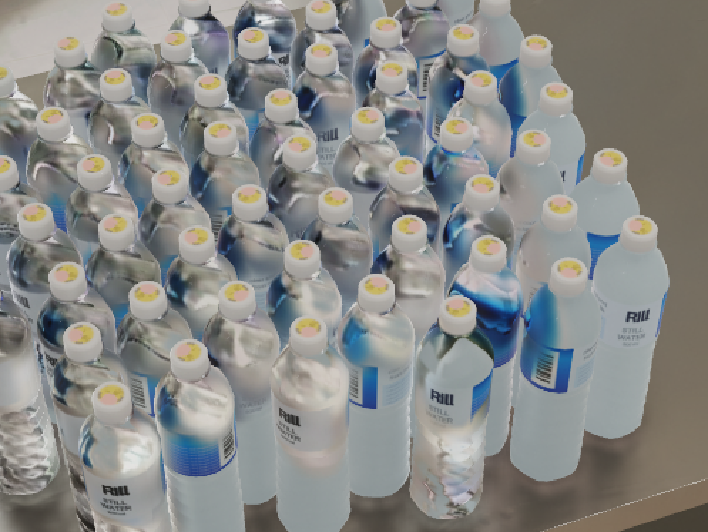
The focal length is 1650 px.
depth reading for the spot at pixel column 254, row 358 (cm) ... 128
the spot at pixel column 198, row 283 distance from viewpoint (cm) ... 132
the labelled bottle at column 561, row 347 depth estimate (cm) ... 130
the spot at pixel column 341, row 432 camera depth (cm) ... 130
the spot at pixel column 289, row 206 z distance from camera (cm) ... 140
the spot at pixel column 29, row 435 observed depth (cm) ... 138
